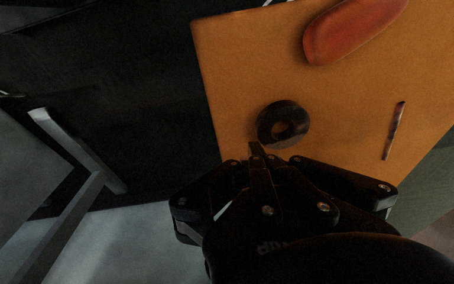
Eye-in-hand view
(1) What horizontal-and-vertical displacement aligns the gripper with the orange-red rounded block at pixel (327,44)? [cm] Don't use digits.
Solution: right: seven centimetres; up: ten centimetres
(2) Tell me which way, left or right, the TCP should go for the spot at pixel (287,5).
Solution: right
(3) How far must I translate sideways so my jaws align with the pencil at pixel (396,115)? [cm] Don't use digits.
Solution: right: twenty-three centimetres
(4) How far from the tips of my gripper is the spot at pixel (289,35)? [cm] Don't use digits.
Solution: thirteen centimetres
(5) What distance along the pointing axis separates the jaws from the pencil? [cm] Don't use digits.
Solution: seven centimetres
